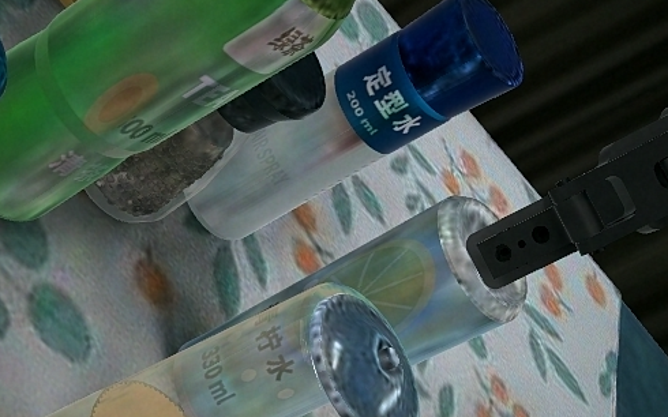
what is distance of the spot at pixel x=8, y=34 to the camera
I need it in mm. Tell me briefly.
Approximately 679mm.
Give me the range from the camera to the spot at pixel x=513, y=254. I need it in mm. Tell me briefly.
It's about 544mm away.
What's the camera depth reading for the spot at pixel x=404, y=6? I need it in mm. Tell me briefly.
I'd estimate 1502mm.
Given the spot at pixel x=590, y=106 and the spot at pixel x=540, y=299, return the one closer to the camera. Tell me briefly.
The spot at pixel x=540, y=299.
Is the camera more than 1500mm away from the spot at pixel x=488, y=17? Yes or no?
no
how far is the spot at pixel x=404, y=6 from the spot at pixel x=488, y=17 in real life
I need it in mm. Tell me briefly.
Just about 828mm.
